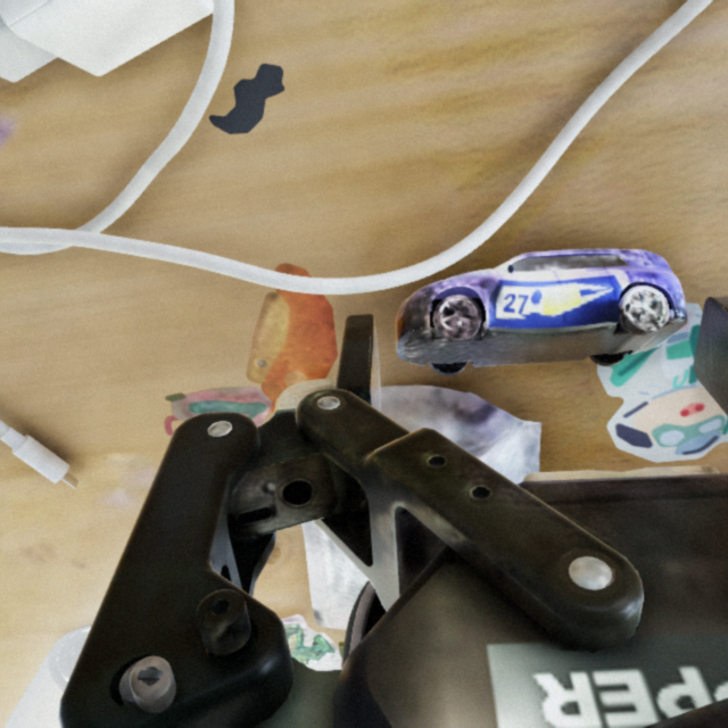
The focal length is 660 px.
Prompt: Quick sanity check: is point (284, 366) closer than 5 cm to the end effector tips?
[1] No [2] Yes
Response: 1

